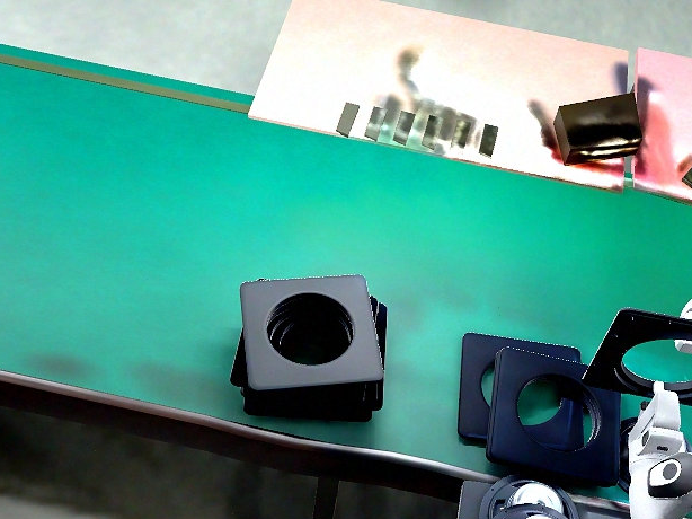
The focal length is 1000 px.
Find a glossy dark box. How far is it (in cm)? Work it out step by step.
Location: (590, 119)
Endpoints: (556, 137), (640, 122)
Size in the image = √((640 − 556)² + (137 − 122)²) = 85 px
Real size ≈ 22.9 cm
Depth = focal length × real size / size in the image = 1000 × 22.9 / 85 = 269.4 cm
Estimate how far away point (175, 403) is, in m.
2.151
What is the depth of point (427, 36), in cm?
297.6
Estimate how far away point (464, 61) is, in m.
2.923
